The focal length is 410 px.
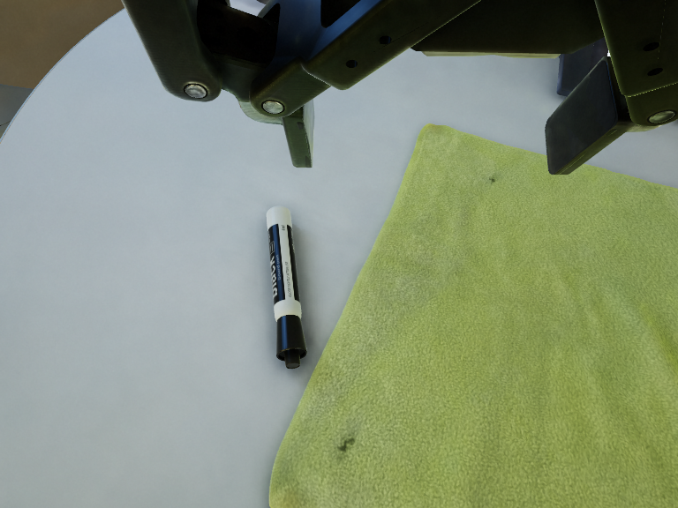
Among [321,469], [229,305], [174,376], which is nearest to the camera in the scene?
[321,469]

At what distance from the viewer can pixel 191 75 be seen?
0.306ft

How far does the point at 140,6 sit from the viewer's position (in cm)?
7.4

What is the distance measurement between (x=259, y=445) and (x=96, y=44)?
46.8 cm

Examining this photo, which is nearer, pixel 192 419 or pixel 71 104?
pixel 192 419

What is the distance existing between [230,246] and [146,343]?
0.087 metres

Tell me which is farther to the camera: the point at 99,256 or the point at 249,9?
the point at 249,9

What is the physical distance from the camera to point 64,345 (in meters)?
0.243

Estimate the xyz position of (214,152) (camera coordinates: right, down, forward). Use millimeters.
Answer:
(-110, -90, 362)

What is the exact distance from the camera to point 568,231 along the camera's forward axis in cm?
33.7

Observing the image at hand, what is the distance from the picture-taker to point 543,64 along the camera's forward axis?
0.525 metres

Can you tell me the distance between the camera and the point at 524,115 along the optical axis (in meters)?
0.446

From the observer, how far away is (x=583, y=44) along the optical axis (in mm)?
84

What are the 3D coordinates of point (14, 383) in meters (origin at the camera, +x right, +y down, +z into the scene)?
(-0.181, 0.072, 0.228)

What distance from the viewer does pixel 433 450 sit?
223mm

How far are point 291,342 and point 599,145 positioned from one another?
17.8 cm

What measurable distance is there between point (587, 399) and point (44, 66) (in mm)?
1579
